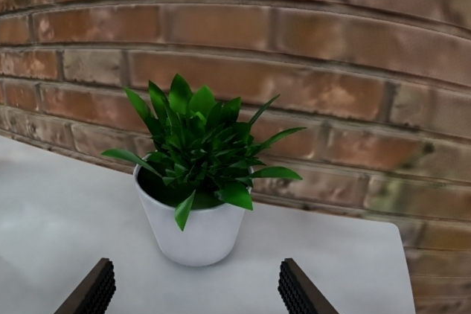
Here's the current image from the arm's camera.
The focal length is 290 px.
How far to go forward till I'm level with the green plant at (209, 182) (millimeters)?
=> 93 millimeters.
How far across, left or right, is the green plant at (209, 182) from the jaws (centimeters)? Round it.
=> Right by 1 centimeter.
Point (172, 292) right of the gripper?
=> No.
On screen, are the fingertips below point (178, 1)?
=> Yes.
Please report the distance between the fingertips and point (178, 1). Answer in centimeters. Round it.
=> 28 centimeters.
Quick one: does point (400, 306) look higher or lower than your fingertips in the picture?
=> In the picture, point (400, 306) appears lower than the fingertips.
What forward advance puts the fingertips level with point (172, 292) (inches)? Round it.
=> 3 inches.
